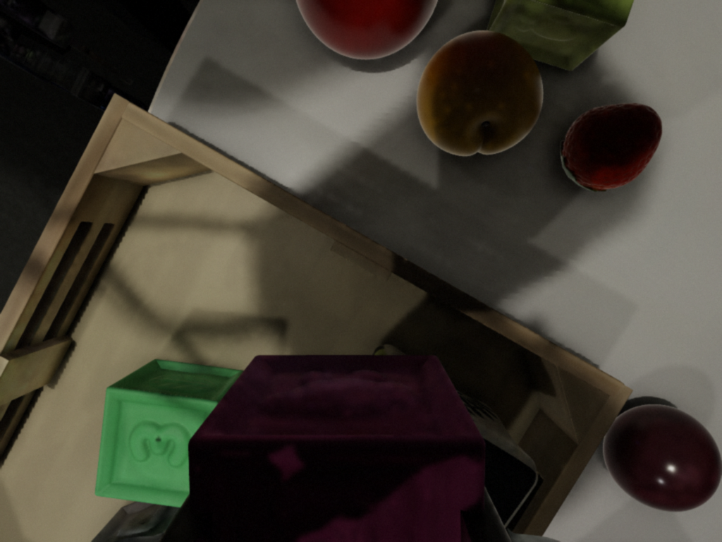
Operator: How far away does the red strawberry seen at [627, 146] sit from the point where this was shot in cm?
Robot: Looks like 22.1 cm.
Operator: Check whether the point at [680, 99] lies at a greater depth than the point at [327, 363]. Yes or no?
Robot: yes
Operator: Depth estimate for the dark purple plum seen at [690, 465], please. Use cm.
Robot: Depth: 22.7 cm.
